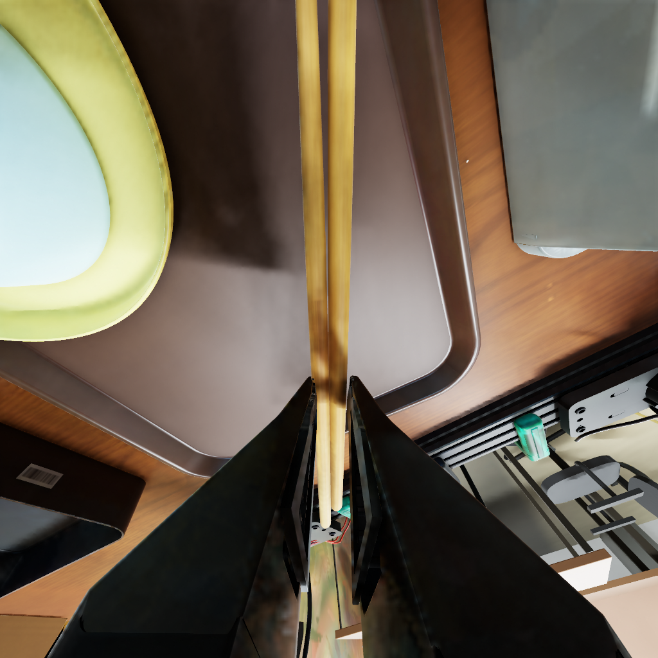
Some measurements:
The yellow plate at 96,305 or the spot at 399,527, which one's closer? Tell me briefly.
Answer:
The spot at 399,527, it seems.
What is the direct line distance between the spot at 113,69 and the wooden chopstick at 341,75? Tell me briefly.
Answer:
roughly 11.2cm
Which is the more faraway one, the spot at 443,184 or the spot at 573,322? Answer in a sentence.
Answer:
The more distant is the spot at 573,322.
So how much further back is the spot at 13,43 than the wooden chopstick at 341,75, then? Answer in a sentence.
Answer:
It's 3.3cm deeper.
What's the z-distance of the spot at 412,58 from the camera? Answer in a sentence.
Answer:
It's 9.2cm away.
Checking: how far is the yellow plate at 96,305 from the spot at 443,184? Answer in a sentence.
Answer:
I get 21.5cm.
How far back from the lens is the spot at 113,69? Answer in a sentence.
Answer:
It's roughly 8.7cm from the lens.
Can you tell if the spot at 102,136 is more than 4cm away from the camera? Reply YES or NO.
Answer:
YES
